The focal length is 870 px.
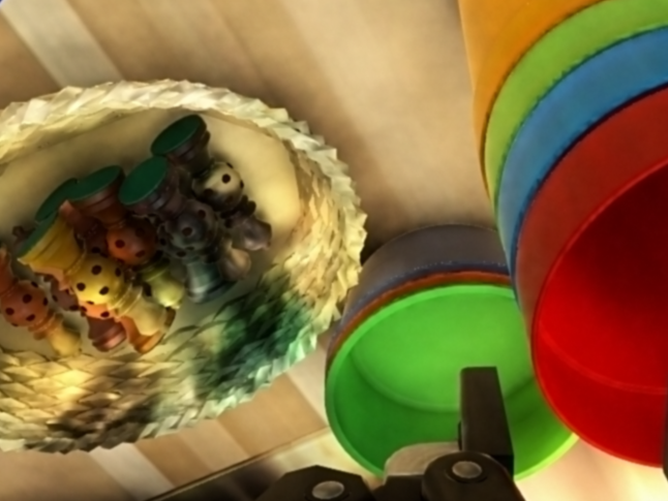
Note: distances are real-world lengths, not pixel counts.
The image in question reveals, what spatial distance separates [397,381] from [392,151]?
128 mm

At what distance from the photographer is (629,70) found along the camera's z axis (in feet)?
0.588

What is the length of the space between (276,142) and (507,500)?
31.0cm

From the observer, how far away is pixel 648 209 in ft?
0.878

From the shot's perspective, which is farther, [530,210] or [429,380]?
[429,380]

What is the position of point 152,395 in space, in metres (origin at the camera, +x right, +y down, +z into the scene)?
(-0.093, 0.075, 0.458)

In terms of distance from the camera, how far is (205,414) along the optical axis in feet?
1.442

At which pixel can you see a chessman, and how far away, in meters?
(237, 214), 0.403 meters

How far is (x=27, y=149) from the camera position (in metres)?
0.402

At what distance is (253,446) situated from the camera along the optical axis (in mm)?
514

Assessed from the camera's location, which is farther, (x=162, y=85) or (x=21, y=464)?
(x=21, y=464)

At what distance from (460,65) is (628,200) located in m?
0.133

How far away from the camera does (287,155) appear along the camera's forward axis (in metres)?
0.407

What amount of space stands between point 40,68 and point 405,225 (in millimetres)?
179

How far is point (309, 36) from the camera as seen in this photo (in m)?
0.378

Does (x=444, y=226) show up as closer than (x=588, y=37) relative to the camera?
No

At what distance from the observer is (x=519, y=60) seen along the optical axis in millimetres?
226

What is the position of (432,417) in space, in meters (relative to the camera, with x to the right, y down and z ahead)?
(0.053, 0.091, 0.465)
